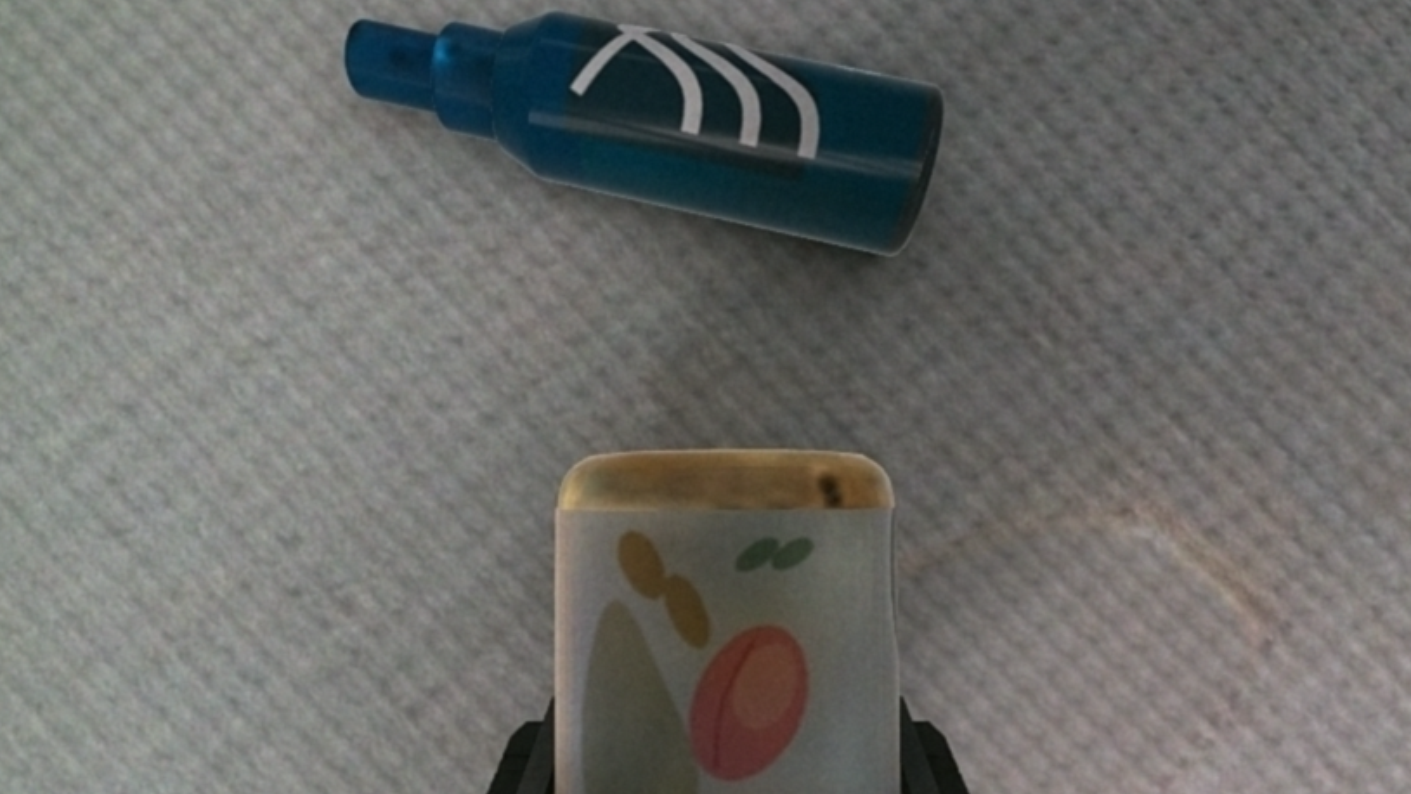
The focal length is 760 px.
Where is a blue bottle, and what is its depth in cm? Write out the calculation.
Position in the image: (600, 75)
Edges: (344, 58), (932, 174)
Apparent span = √((932 − 344)² + (174 − 58)²) = 599 px
Actual span ≈ 14.7 cm
Depth = focal length × actual span / apparent span = 760 × 14.7 / 599 = 18.7 cm
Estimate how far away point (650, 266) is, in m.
0.219
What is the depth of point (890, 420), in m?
0.218
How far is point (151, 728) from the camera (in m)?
0.216
